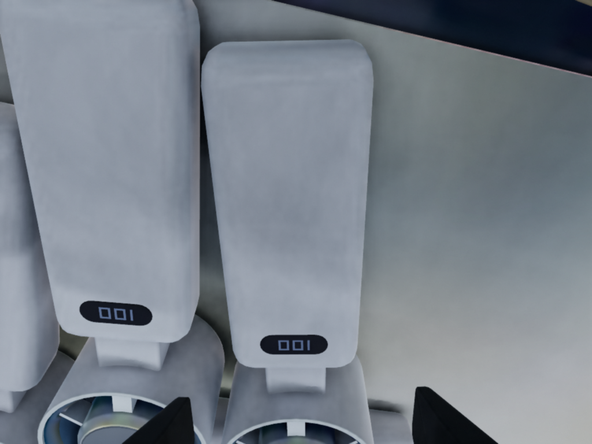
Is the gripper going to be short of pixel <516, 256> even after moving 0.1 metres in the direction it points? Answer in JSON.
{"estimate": false}

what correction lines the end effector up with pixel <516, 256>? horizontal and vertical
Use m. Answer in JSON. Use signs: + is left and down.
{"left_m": -0.078, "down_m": -0.012}

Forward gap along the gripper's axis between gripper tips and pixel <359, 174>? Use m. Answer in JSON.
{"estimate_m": 0.024}

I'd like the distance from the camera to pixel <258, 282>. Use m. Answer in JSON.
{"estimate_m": 0.127}

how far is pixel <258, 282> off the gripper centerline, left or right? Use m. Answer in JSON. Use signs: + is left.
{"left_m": 0.013}

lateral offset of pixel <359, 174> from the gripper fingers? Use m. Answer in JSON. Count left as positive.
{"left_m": -0.014}

